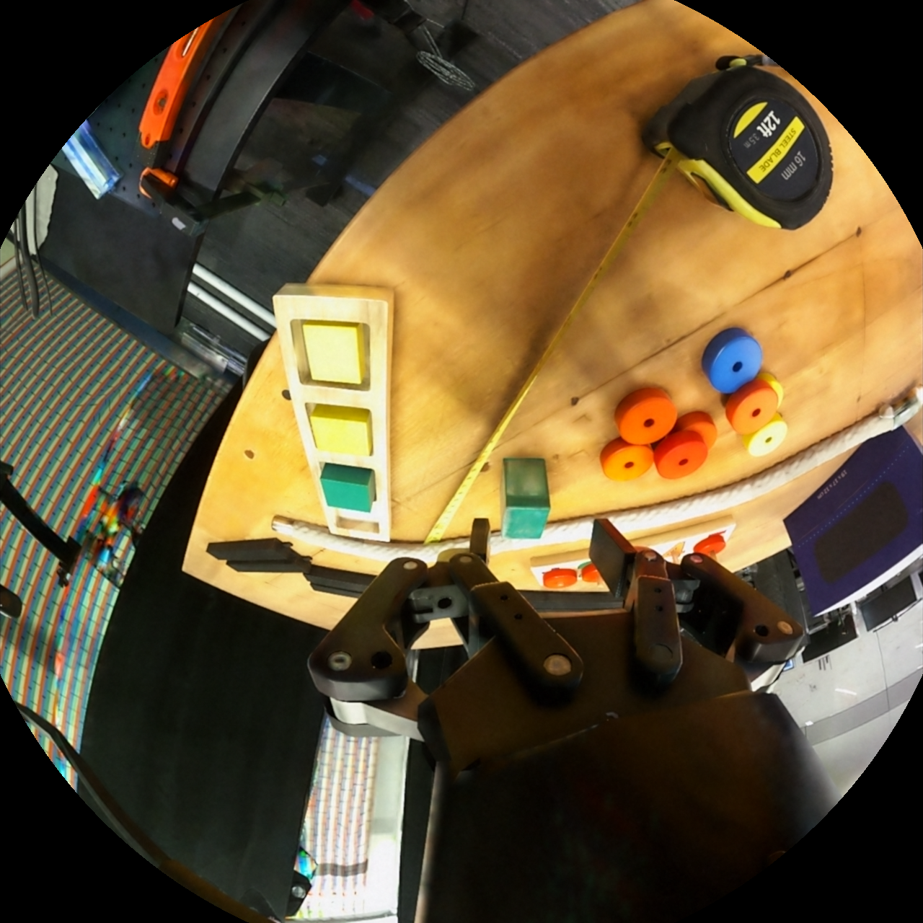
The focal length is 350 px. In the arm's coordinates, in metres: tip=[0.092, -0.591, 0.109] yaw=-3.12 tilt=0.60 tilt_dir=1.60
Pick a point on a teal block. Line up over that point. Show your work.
Teal block: pixel (531, 510)
Going straight down, the gripper lands at: (529, 435)
Offset right in the image ≈ 0.001 m
Offset up in the image ≈ -0.022 m
Image right, in the arm's axes = (cos(yaw), sin(yaw)) = (cos(-3.12), sin(-3.12)) = (-1.000, -0.022)
Image up, in the arm's axes = (-sin(yaw), cos(yaw)) = (0.022, -1.000)
Move = offset right × image right + offset up × image up = 0.001 × (-1.000, -0.022) + (-0.022) × (0.022, -1.000) = (-0.001, 0.022) m
Target = tip + move = (0.092, -0.591) + (-0.001, 0.022) = (0.091, -0.569) m
Distance to move = √((-0.001)² + 0.022²) = 0.022 m
Lined up before moving (within 0.02 m)? 0.022 ≥ 0.02, so no
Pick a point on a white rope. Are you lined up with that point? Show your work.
White rope: pixel (642, 516)
Going straight down, the gripper lands at: (529, 435)
Offset right in the image ≈ 0.103 m
Offset up in the image ≈ -0.077 m
Image right, in the arm's axes = (cos(yaw), sin(yaw)) = (cos(-3.12), sin(-3.12)) = (-1.000, -0.022)
Image up, in the arm's axes = (-sin(yaw), cos(yaw)) = (0.022, -1.000)
Move = offset right × image right + offset up × image up = 0.103 × (-1.000, -0.022) + (-0.077) × (0.022, -1.000) = (-0.105, 0.075) m
Target = tip + move = (0.092, -0.591) + (-0.105, 0.075) = (-0.013, -0.516) m
Distance to move = √((-0.105)² + 0.075²) = 0.129 m
Lined up (within 0.02 m)? 0.129 ≥ 0.02, so no
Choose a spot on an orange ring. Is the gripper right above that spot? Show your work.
Orange ring: pixel (635, 409)
Going straight down, the gripper lands at: (529, 435)
Offset right in the image ≈ 0.054 m
Offset up in the image ≈ 0.034 m
Image right, in the arm's axes = (cos(yaw), sin(yaw)) = (cos(-3.12), sin(-3.12)) = (-1.000, -0.022)
Image up, in the arm's axes = (-sin(yaw), cos(yaw)) = (0.022, -1.000)
Move = offset right × image right + offset up × image up = 0.054 × (-1.000, -0.022) + 0.034 × (0.022, -1.000) = (-0.053, -0.035) m
Target = tip + move = (0.092, -0.591) + (-0.053, -0.035) = (0.039, -0.626) m
Distance to move = √((-0.053)² + (-0.035)²) = 0.064 m
Lined up (within 0.02 m)? 0.064 ≥ 0.02, so no
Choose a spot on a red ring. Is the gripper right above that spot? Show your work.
Red ring: pixel (671, 466)
Going straight down, the gripper lands at: (529, 435)
Offset right in the image ≈ 0.090 m
Offset up in the image ≈ -0.002 m
Image right, in the arm's axes = (cos(yaw), sin(yaw)) = (cos(-3.12), sin(-3.12)) = (-1.000, -0.022)
Image up, in the arm's axes = (-sin(yaw), cos(yaw)) = (0.022, -1.000)
Move = offset right × image right + offset up × image up = 0.090 × (-1.000, -0.022) + (-0.002) × (0.022, -1.000) = (-0.090, 0.000) m
Target = tip + move = (0.092, -0.591) + (-0.090, 0.000) = (0.002, -0.591) m
Distance to move = √((-0.090)² + 0.000²) = 0.090 m
Lined up (within 0.02 m)? 0.090 ≥ 0.02, so no
